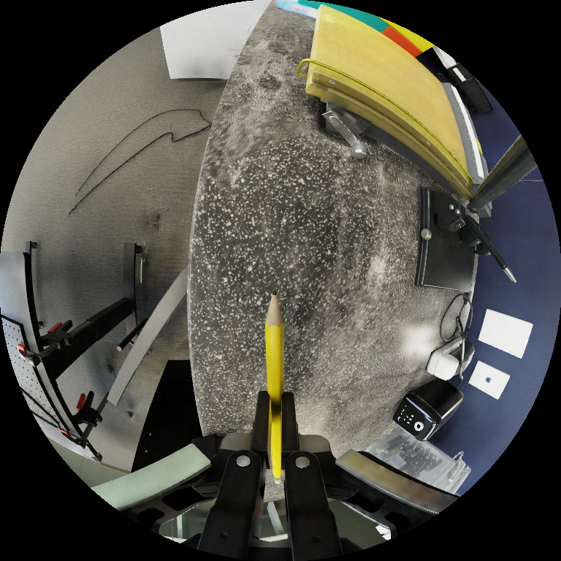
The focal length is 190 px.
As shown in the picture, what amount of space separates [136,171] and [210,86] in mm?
721

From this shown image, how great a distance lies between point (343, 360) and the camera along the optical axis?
21.6cm

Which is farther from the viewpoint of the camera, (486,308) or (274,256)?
(486,308)

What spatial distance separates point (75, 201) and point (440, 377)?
5.688 feet

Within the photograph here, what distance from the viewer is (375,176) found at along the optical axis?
7.40 inches

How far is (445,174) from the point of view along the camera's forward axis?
0.573 ft

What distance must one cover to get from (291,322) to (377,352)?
144 millimetres

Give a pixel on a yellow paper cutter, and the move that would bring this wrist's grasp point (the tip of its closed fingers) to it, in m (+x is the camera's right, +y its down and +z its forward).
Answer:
(357,85), offset (0.077, -0.254, 0.017)

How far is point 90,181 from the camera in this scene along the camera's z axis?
642mm

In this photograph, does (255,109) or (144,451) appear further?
(144,451)

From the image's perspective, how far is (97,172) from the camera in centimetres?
64.9

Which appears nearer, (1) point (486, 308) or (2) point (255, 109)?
(2) point (255, 109)

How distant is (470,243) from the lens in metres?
0.20

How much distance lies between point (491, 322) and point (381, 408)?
358 mm

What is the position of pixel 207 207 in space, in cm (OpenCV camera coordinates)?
(-6.2, -6.1, 14.8)

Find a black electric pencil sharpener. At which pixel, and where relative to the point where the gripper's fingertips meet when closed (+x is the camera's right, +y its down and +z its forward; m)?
(424,405), offset (0.268, 0.166, 0.145)

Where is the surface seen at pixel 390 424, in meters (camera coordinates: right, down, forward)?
(0.252, 0.330, 0.307)

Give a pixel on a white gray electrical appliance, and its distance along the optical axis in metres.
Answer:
[441, 360], 0.258 metres

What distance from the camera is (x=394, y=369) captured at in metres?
0.26

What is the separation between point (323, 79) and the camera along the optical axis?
0.330ft
